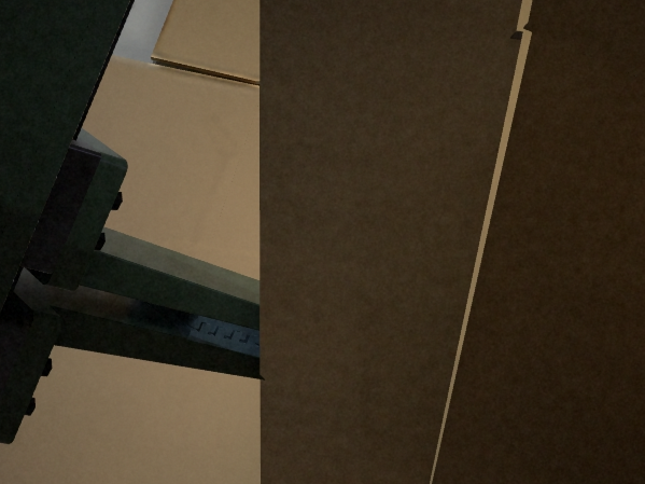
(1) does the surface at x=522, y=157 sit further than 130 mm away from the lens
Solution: yes
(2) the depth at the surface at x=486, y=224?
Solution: The depth is 560 mm.
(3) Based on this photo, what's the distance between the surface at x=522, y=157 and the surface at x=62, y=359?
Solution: It comes to 292 mm.
